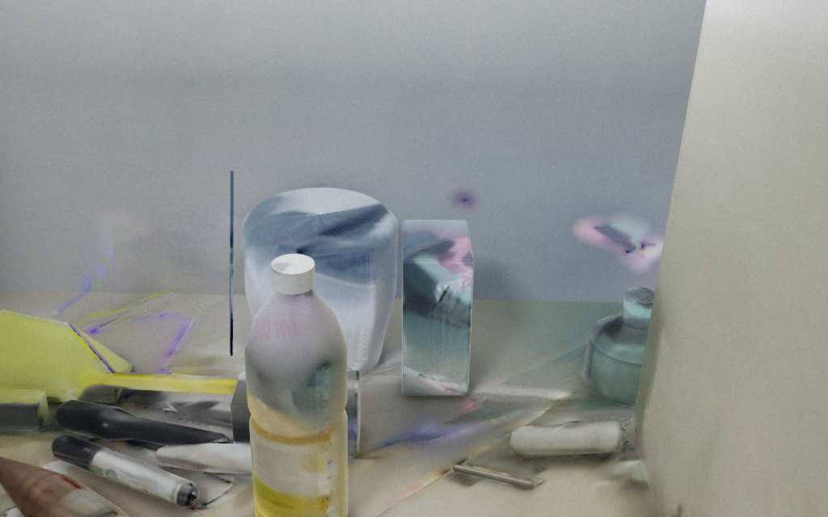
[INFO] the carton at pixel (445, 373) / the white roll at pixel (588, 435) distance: 15 centimeters
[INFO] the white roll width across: 3 centimeters
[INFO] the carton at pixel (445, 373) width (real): 7 centimeters
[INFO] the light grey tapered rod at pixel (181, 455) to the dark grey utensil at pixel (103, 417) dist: 9 centimeters
